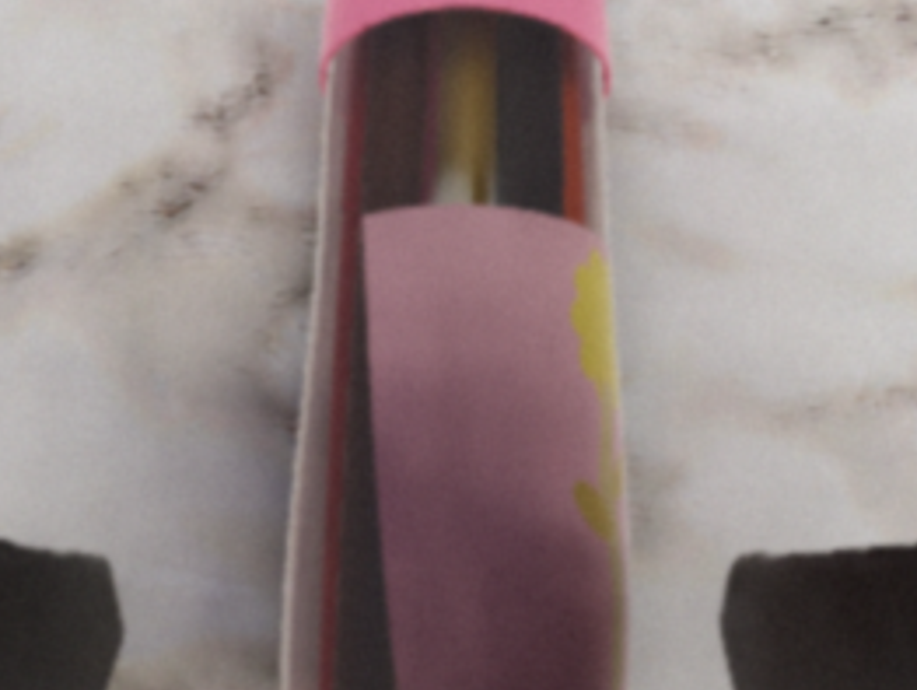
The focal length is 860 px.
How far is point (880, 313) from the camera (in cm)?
13.6
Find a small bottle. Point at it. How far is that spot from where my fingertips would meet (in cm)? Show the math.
Where the fingertips would meet: at (420, 552), depth ≈ 8.7 cm
Small bottle: at (456, 145), depth ≈ 9.9 cm
Ahead = object depth - fingertip depth = 9.9 - 8.7 = 1.2 cm
Right of the fingertips ≈ 0.4 cm
Down from the fingertips ≈ -4.4 cm
Total distance = sqrt(ahead^2 + right^2 + down^2) = sqrt(1.2^2 + 0.4^2 + (-4.4)^2) = 4.6 cm
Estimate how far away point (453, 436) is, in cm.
8.9
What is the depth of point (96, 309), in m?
0.137
